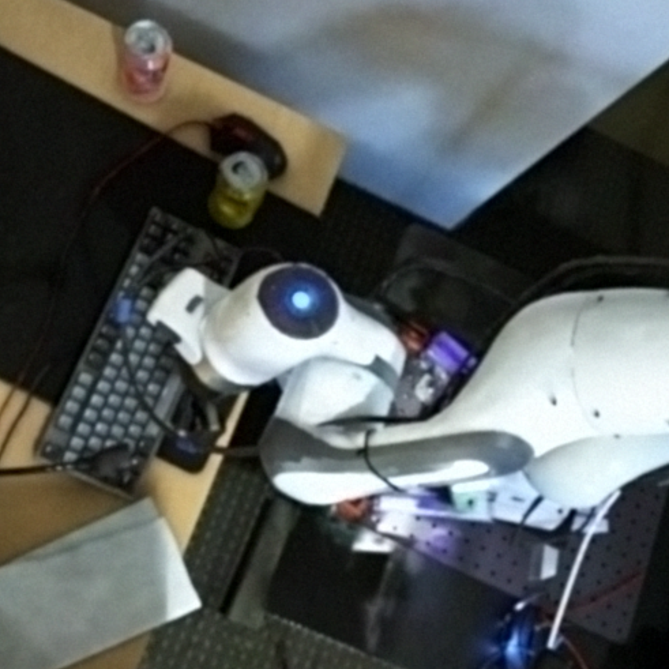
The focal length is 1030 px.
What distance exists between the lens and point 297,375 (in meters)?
0.919

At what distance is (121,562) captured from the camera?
4.127ft

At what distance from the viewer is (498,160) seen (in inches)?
80.21

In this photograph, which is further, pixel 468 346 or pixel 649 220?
pixel 649 220

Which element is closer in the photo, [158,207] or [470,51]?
[158,207]

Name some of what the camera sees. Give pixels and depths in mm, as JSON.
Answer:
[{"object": "yellow soda can", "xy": [247, 196], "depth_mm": 1305}, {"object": "pink soda can", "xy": [143, 75], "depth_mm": 1336}, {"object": "white paper", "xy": [61, 586], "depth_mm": 1232}]

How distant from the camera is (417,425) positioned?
824mm

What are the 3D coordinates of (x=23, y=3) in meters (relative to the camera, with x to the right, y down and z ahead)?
(-0.426, -0.454, 1.406)

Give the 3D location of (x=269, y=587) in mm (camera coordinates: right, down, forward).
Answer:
(-84, 327, 1330)

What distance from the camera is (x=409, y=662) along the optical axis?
1.353 meters

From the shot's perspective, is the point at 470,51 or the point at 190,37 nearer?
the point at 470,51

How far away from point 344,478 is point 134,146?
707mm

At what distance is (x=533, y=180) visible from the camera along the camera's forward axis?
2483mm

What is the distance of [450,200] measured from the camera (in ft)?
7.375

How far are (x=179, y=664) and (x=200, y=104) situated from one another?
43.71 inches

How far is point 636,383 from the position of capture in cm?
71.4

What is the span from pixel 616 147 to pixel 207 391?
1.834 meters

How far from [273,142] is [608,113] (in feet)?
4.309
